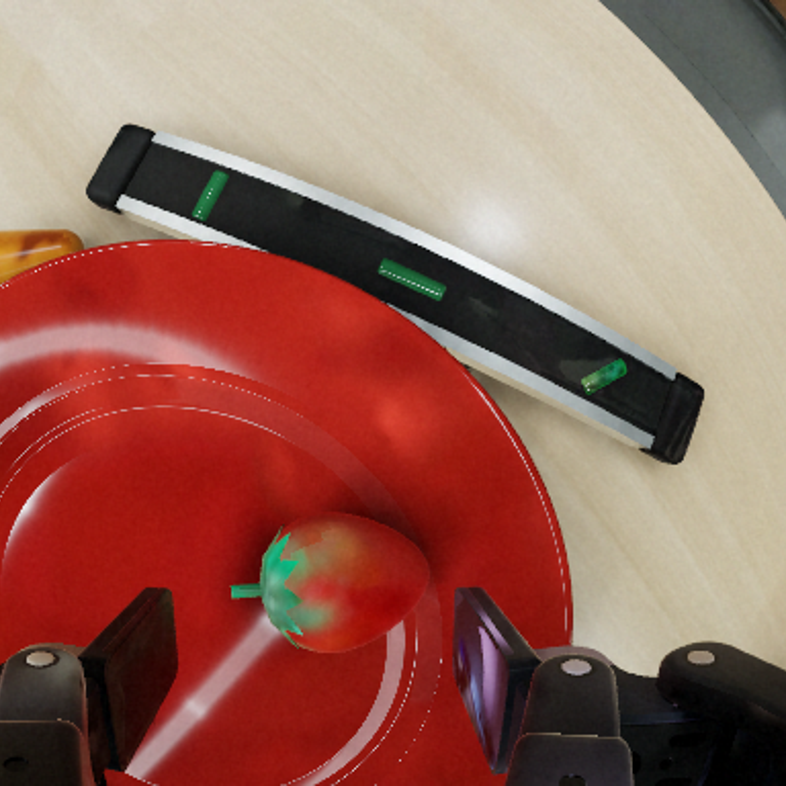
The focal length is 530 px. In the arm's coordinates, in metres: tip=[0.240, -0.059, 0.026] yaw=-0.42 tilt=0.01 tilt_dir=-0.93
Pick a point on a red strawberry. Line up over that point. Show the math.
Red strawberry: at (346, 590)
Where the gripper would land: (314, 603)
Offset right in the image ≈ 0.009 m
Offset up in the image ≈ 0.003 m
Image right, in the arm's axes = (cos(yaw), sin(yaw)) = (cos(-0.42), sin(-0.42)) = (0.913, -0.408)
Image up, in the arm's axes = (-sin(yaw), cos(yaw)) = (0.408, 0.913)
Move = offset right * image right + offset up * image up = 0.009 * (0.913, -0.408) + 0.003 * (0.408, 0.913) = (0.009, -0.001) m
Goal = tip + move = (0.240, -0.059) + (0.009, -0.001) = (0.249, -0.060) m
Length of the move = sqrt(0.009^2 + (-0.001)^2) = 0.009 m
Lined up before moving (within 0.02 m)? 0.009 < 0.02, so yes
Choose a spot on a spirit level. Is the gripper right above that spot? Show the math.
Spirit level: at (586, 385)
Where the gripper would land: (314, 603)
Offset right in the image ≈ 0.088 m
Offset up in the image ≈ 0.055 m
Image right, in the arm's axes = (cos(yaw), sin(yaw)) = (cos(-0.42), sin(-0.42)) = (0.913, -0.408)
Image up, in the arm's axes = (-sin(yaw), cos(yaw)) = (0.408, 0.913)
Move = offset right * image right + offset up * image up = 0.088 * (0.913, -0.408) + 0.055 * (0.408, 0.913) = (0.103, 0.014) m
Goal = tip + move = (0.240, -0.059) + (0.103, 0.014) = (0.343, -0.045) m
Length of the move = sqrt(0.103^2 + 0.014^2) = 0.104 m
Lined up (within 0.02 m)? 0.104 >= 0.02, so no
